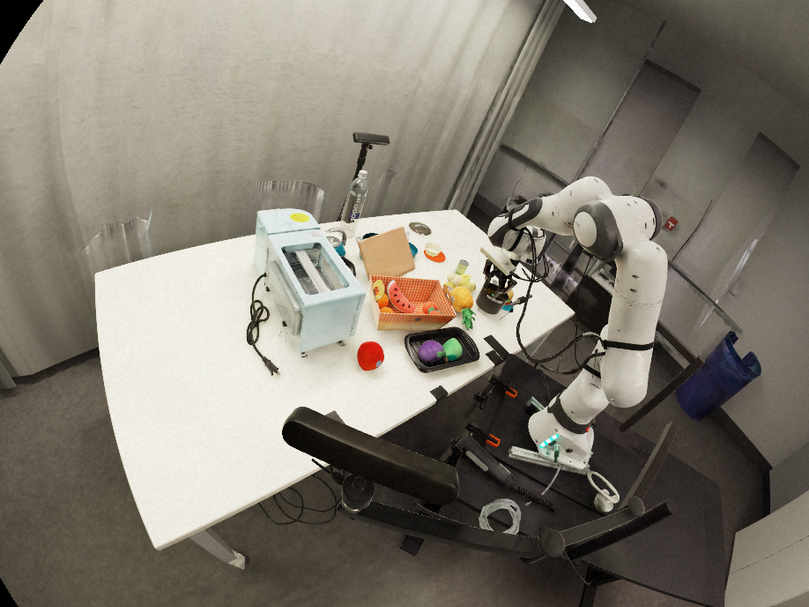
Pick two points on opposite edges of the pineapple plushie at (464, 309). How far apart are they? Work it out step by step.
True size ≈ 16.4 cm
Endpoints: (458, 286), (469, 328)
Size in pixels = √((469 - 458)² + (328 - 286)²) = 43 px
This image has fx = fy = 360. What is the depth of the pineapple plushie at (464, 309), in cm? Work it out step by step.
Depth = focal length × true size / size in pixels = 360 × 16.4 / 43 = 137.3 cm
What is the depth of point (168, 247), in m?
1.245
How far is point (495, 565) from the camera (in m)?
1.393
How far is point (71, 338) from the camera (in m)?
1.023
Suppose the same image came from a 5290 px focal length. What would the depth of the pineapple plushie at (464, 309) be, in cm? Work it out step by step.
Depth = focal length × true size / size in pixels = 5290 × 16.4 / 43 = 2017.6 cm
